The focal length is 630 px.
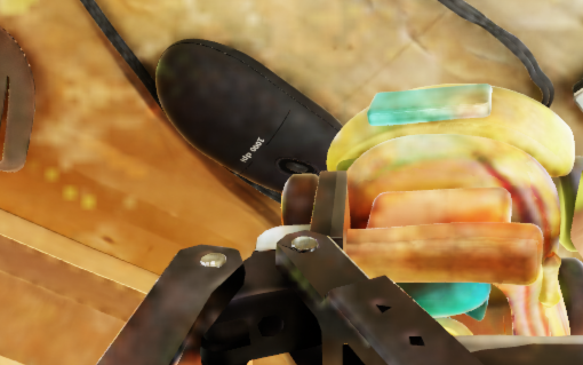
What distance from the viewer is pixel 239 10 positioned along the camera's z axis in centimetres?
30.6

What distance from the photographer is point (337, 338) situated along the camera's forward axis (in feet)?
0.324

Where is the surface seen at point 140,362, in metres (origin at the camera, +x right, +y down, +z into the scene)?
(-0.022, 0.026, 0.093)

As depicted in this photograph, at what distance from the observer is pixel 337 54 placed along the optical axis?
31.2cm

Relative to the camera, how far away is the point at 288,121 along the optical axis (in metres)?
0.314

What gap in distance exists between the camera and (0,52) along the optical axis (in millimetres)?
338

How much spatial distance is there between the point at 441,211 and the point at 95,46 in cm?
24.7

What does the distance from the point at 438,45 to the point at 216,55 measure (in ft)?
0.354

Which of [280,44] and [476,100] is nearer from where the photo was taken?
[476,100]

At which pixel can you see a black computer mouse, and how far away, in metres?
[197, 78], 0.307 metres

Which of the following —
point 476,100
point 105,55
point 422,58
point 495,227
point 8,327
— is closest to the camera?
point 495,227

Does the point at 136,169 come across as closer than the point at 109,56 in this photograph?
No

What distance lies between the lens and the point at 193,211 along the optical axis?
0.402m

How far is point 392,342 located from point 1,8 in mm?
312

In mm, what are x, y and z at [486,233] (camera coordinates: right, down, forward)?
(42, 11, 132)

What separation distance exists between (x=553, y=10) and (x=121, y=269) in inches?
12.54

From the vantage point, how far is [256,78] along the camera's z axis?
0.311m

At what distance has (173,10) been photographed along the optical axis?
0.312m
